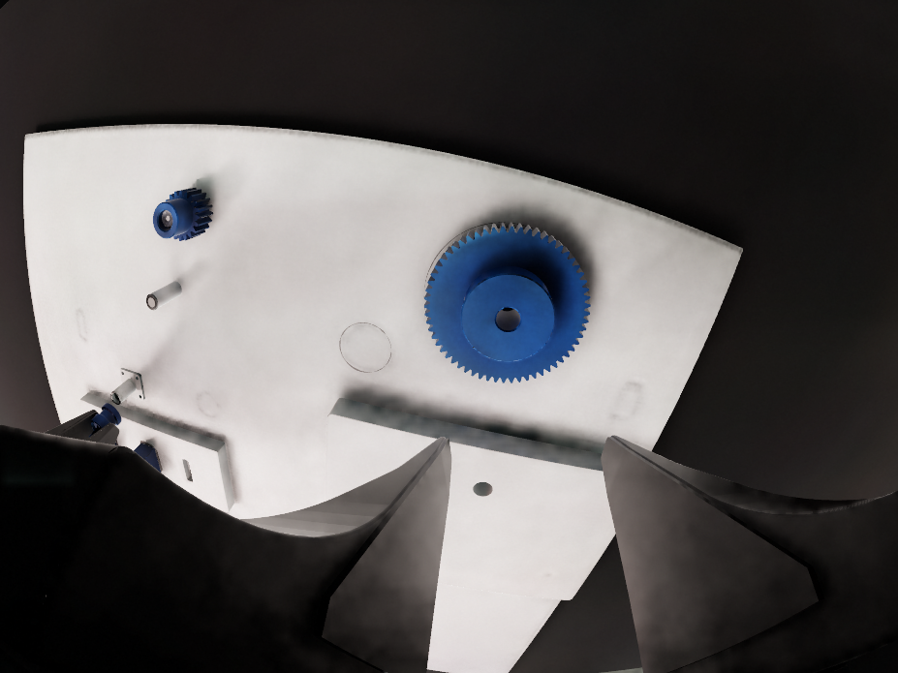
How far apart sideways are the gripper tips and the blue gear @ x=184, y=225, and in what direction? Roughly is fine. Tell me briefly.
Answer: Maybe 5 inches left.
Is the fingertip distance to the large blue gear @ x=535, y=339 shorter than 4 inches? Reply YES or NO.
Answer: YES.
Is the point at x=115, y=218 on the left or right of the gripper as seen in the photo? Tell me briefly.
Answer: Left for the point at x=115, y=218.
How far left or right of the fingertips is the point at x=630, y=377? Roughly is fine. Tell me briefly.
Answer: 2 inches right to line up with the point at x=630, y=377.
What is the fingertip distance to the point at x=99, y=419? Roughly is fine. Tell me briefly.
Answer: 9 inches from the fingertips.
